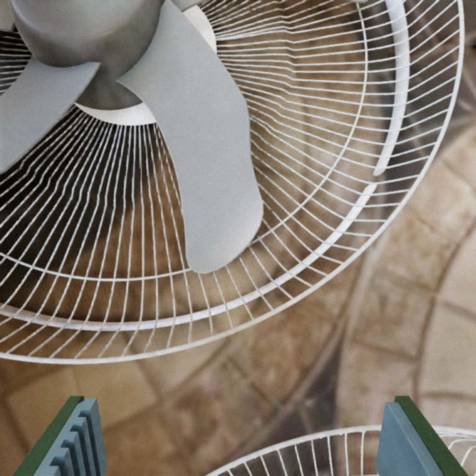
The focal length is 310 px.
Input: Operator check: the white wire fan cage at (x=196, y=18) left or right of TCP?
A: right
B: left
Output: B: left
Input: Could you estimate how far the surface at (x=11, y=88) is from the fingertips of the gripper?
A: 47.3 cm
B: 23.6 cm
C: 94.9 cm
Output: B: 23.6 cm
Input: Are my fingertips within 40 cm of the surface at (x=73, y=80)?
A: No
B: Yes
Output: B: Yes
Input: How far above or below the gripper's pointing line does the white wire fan cage at (x=196, y=18) sit in the in-hand camera?
A: 16.9 cm up
B: 16.9 cm down
Output: A: 16.9 cm up
Input: my fingertips and the surface at (x=279, y=46): how far apart?
A: 26.6 cm
B: 17.7 cm
Output: A: 26.6 cm
Input: What's the forward offset of the white wire fan cage at (x=196, y=18) from the fingertips along the tool axis?
A: 21.8 cm
B: 30.8 cm
Output: A: 21.8 cm
